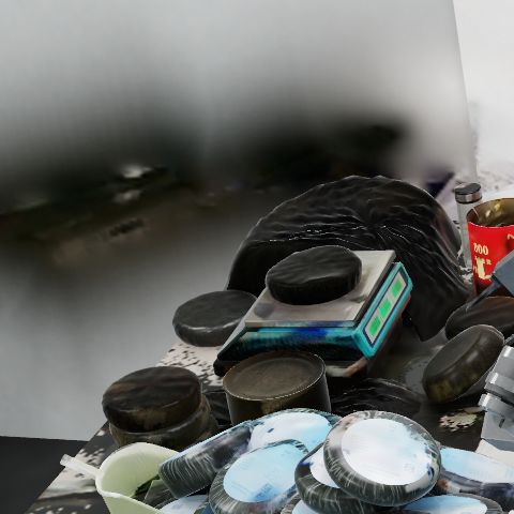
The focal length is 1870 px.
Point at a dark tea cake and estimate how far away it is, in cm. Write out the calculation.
Location: (477, 356)
Endpoints: (426, 395), (497, 330)
Size in pixels = sqrt((497 - 426)^2 + (395 - 330)^2) = 96 px
Real size: about 18.9 cm
Distance from the camera = focal length * real size / size in pixels = 1870 * 18.9 / 96 = 368.2 cm
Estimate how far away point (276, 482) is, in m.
3.177
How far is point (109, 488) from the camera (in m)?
3.480
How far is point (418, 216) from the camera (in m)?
4.287
